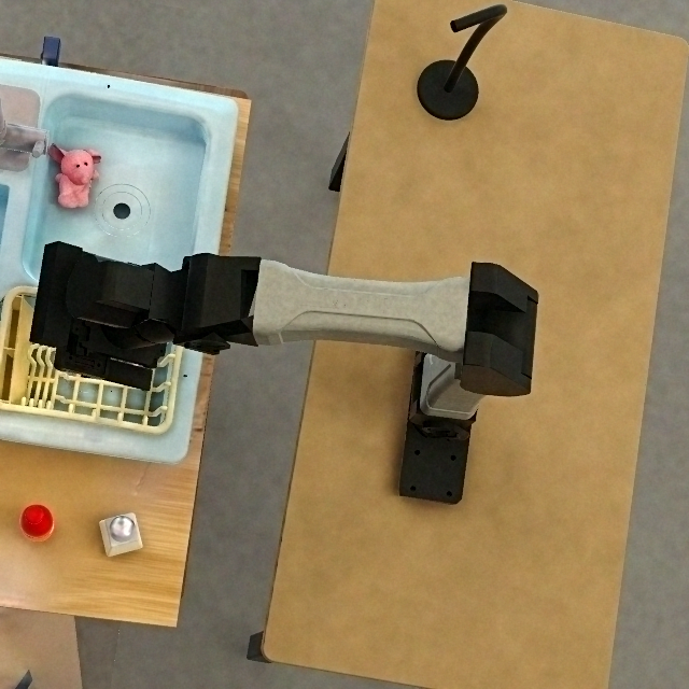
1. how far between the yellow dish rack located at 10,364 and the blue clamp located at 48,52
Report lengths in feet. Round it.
1 ft.
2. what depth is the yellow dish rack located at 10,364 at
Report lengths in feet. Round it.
6 ft.
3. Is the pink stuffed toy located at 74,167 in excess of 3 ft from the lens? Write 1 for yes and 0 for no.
1
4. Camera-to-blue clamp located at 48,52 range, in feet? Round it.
6 ft.
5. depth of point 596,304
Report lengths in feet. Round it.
6 ft.
